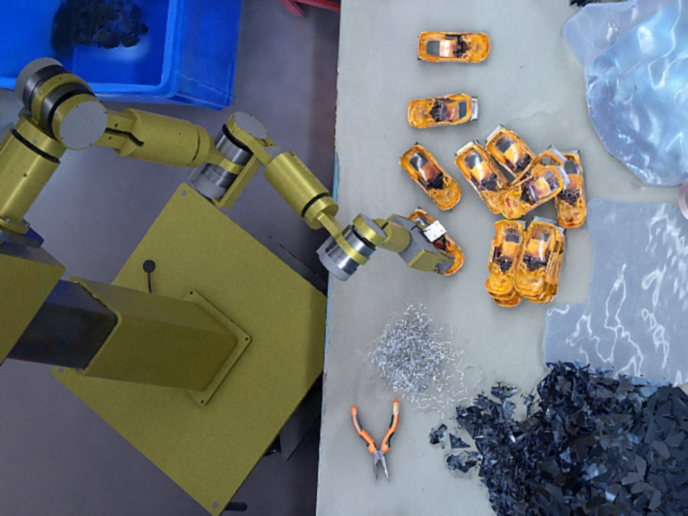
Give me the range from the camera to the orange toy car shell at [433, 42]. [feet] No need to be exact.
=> 15 feet
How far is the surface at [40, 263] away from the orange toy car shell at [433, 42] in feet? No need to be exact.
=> 3 feet
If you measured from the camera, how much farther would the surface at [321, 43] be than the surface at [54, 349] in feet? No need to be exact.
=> 3 feet
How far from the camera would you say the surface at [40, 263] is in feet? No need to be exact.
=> 14 feet
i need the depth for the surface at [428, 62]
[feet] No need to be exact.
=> 15 feet
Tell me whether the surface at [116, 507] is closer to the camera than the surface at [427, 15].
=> no
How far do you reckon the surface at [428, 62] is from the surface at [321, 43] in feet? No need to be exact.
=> 3 feet
